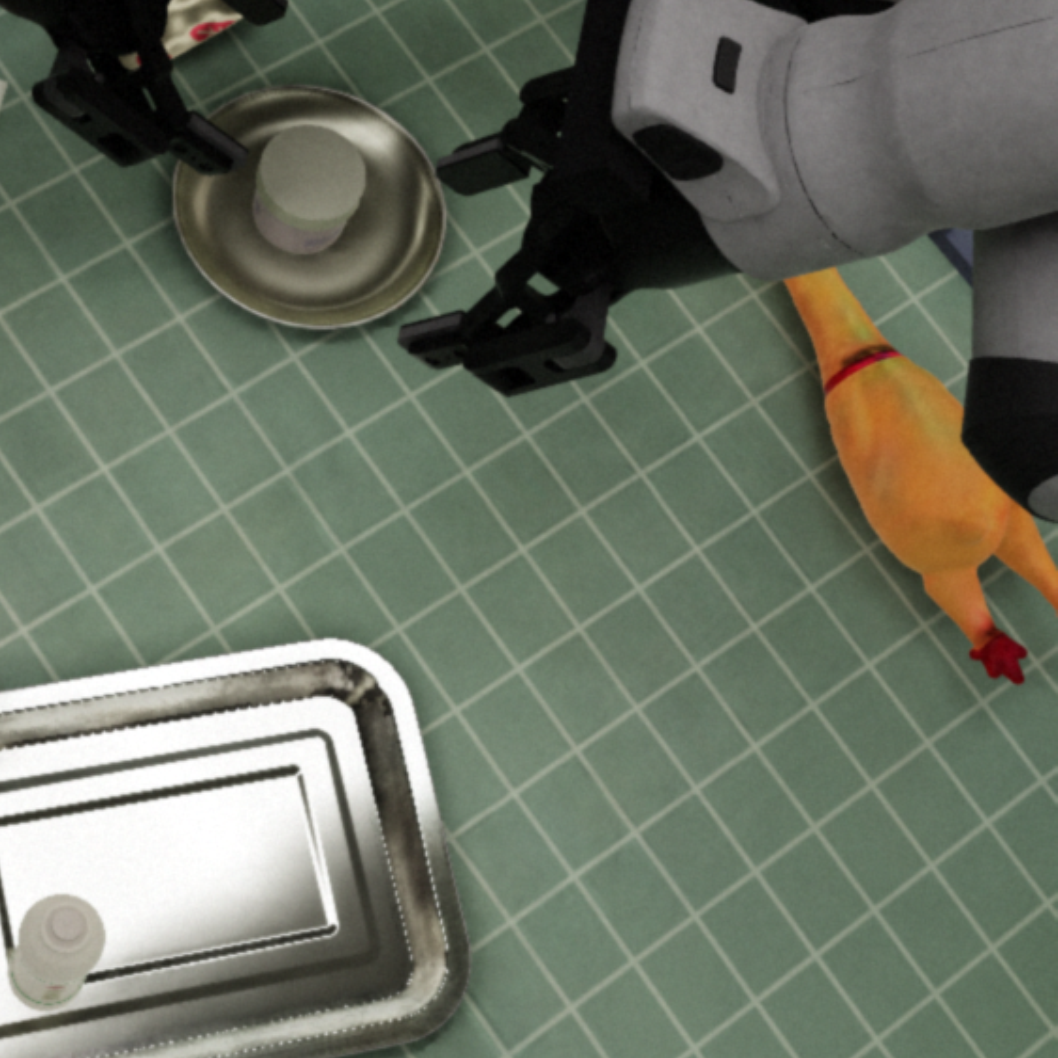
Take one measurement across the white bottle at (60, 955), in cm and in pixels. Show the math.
Real size ~ 3.3 cm
Endpoints: (17, 933), (90, 970)
Apparent size = sqrt((90 - 17)**2 + (970 - 933)**2) = 82 px
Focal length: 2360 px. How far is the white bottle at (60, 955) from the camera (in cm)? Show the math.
Depth = focal length * real size / apparent size = 2360 * 3.3 / 82 = 95.0 cm
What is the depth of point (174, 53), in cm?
119.6
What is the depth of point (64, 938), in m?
0.925
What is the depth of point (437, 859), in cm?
107.1
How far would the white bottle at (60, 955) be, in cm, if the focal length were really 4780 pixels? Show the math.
Depth = focal length * real size / apparent size = 4780 * 3.3 / 82 = 192.4 cm
